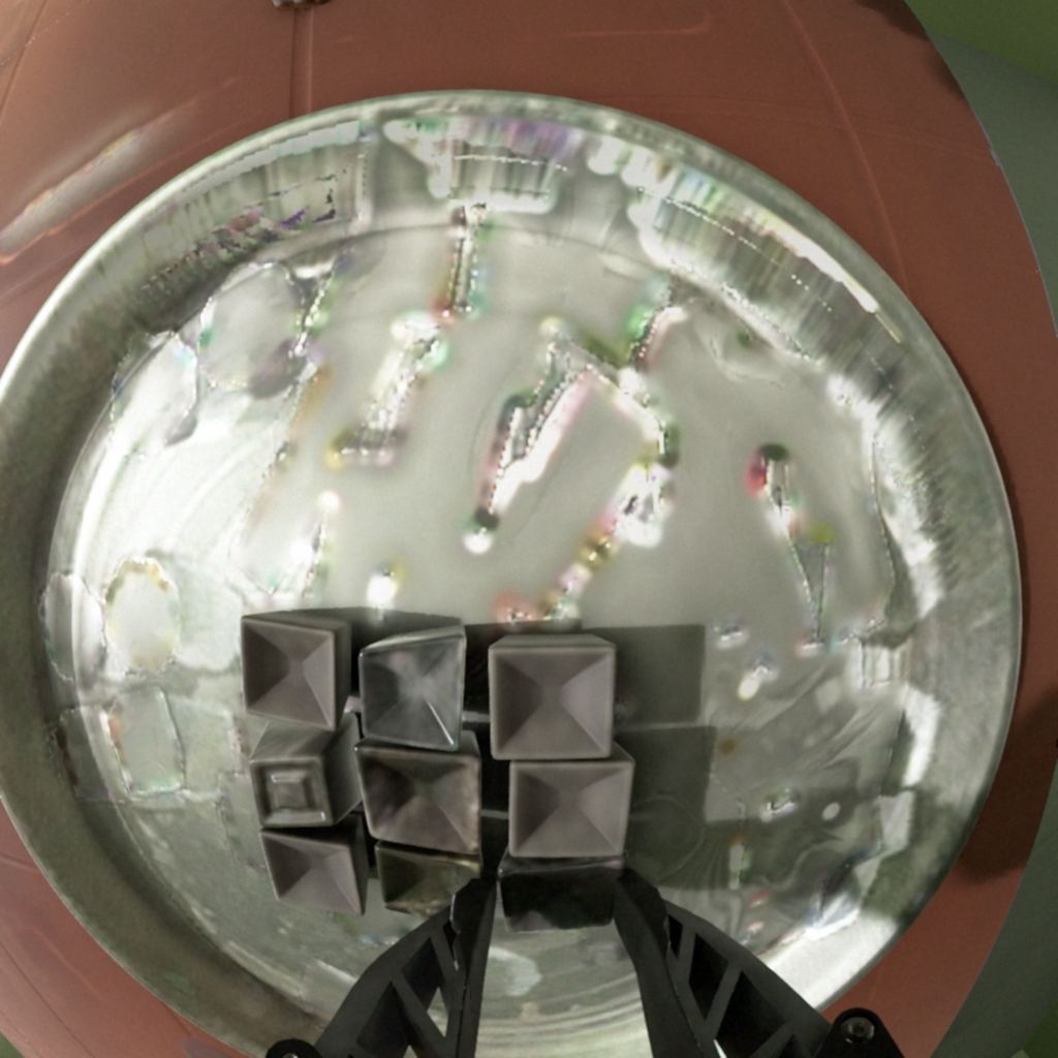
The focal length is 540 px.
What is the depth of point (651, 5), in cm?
9.9
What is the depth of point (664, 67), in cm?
10.2
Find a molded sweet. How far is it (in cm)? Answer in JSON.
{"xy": [546, 720], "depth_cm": 10.1}
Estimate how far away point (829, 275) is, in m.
0.089
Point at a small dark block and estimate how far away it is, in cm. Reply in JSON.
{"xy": [550, 907], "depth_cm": 10.5}
